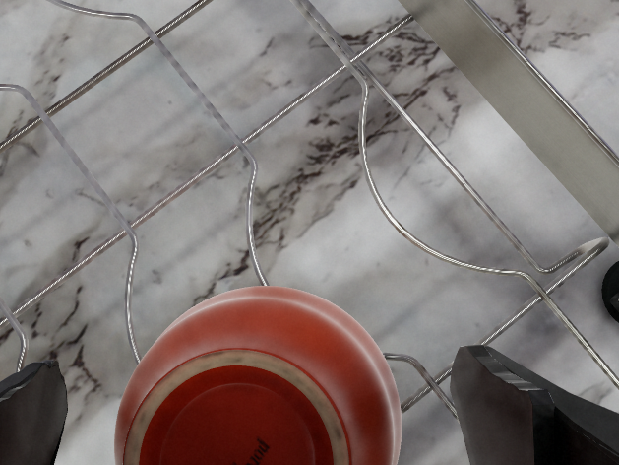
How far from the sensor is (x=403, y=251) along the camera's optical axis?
223 mm

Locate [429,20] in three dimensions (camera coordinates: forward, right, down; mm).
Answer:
(177, 33, -57)

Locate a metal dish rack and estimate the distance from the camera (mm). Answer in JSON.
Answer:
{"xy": [559, 146], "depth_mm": 163}

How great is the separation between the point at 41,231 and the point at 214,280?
6.3 centimetres

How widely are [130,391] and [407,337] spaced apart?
11.2 cm

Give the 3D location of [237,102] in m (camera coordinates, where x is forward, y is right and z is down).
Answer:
(0.233, -0.026, -0.046)

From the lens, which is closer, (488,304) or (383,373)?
(383,373)

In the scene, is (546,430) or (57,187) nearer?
(546,430)

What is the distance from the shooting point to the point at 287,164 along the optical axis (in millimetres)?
229

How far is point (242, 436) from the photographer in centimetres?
11.3

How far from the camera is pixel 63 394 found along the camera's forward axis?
14.9 cm

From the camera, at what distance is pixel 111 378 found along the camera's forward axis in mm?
218

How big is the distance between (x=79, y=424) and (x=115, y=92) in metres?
0.115

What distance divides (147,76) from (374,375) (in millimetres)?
151

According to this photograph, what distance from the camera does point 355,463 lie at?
0.375 ft

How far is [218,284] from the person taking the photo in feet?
0.729

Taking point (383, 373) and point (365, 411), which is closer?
point (365, 411)

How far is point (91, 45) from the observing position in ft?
0.780
